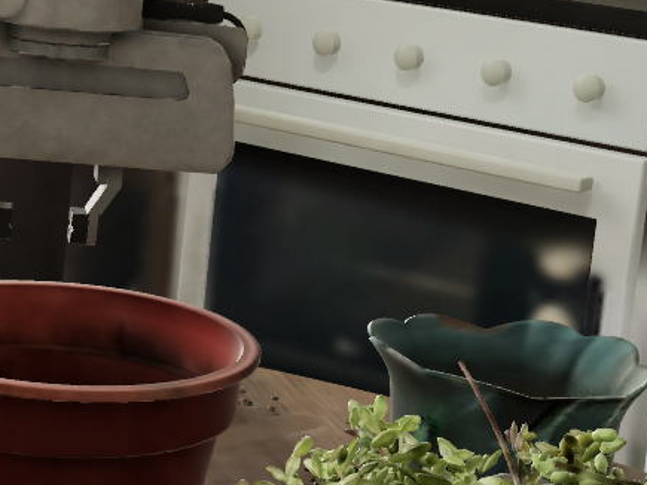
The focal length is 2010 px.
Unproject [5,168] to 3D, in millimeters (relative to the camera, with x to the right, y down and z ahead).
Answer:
(-440, -101, 2764)

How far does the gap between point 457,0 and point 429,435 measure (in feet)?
5.536

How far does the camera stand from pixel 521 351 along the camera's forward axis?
0.926 metres

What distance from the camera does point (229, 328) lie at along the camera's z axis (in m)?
0.765

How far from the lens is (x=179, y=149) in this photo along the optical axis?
1085mm

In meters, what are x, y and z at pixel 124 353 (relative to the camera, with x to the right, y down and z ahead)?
(-0.079, 0.044, 0.802)

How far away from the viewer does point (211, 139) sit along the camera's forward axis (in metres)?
1.088

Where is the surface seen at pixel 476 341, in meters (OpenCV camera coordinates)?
(0.069, 0.045, 0.927)

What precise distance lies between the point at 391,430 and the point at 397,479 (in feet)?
0.072

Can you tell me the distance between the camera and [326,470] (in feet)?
1.820

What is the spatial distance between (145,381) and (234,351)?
54 millimetres

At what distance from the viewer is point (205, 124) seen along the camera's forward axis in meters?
1.085

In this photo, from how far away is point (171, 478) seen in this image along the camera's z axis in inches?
27.85

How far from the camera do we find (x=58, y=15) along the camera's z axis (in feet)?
3.384

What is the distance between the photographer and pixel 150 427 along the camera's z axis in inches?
26.97
